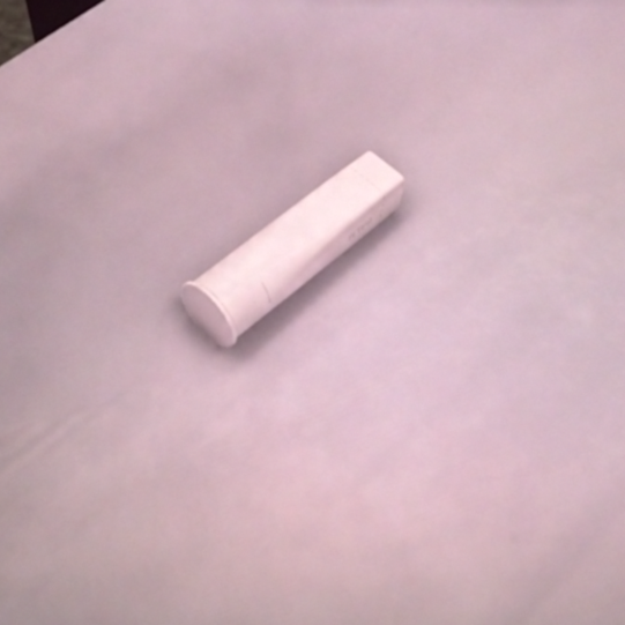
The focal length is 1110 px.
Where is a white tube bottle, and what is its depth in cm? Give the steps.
Pixel: (346, 214)
Edge pixels: (196, 324), (388, 165)
Span in pixels = √((388 - 196)² + (324 - 165)²) = 249 px
True span ≈ 9.0 cm
Distance = focal length × true span / span in pixels = 1110 × 9.0 / 249 = 40.1 cm
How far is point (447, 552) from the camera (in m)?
0.340
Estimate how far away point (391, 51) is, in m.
0.447
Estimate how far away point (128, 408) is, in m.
0.361
